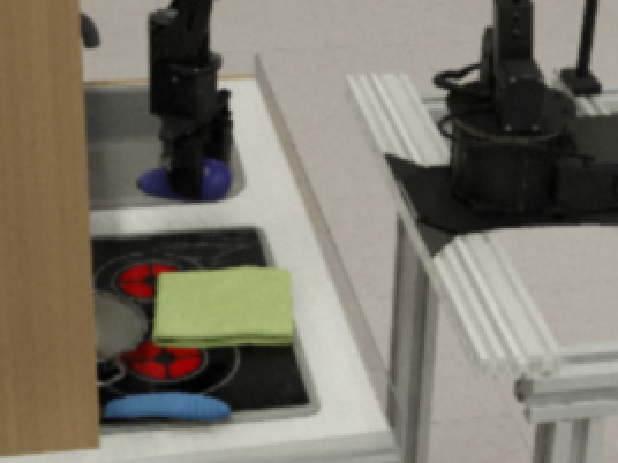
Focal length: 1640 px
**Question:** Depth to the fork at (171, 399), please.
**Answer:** About 1.14 m

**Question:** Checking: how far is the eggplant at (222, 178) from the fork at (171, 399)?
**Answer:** About 0.22 m

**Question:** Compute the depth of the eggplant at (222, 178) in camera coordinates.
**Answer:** About 1.29 m

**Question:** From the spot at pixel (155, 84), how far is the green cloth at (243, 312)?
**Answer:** About 0.19 m

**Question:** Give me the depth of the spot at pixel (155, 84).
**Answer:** About 1.27 m

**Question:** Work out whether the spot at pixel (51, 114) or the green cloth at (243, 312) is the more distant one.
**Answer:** The green cloth at (243, 312)

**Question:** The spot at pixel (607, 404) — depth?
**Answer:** About 1.17 m

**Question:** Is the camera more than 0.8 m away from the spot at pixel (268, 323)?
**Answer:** Yes

